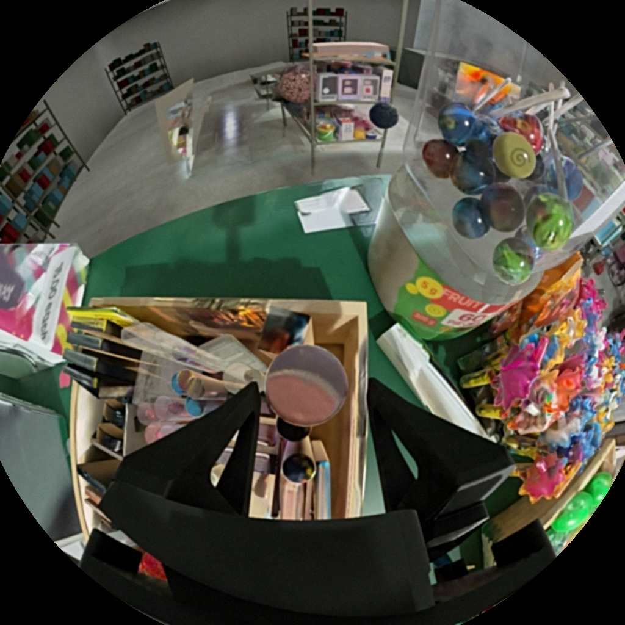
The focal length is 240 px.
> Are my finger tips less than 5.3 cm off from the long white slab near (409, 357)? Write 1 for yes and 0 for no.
0
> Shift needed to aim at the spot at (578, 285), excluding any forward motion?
right 30.8 cm / up 5.0 cm
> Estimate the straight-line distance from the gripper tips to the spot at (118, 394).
15.6 cm
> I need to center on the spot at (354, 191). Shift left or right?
right
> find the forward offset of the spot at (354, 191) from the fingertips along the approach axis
28.0 cm
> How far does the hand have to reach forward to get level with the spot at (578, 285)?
5.7 cm
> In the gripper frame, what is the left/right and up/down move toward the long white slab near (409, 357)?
right 9.1 cm / down 4.2 cm
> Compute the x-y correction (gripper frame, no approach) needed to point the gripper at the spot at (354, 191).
right 6.6 cm / up 11.7 cm
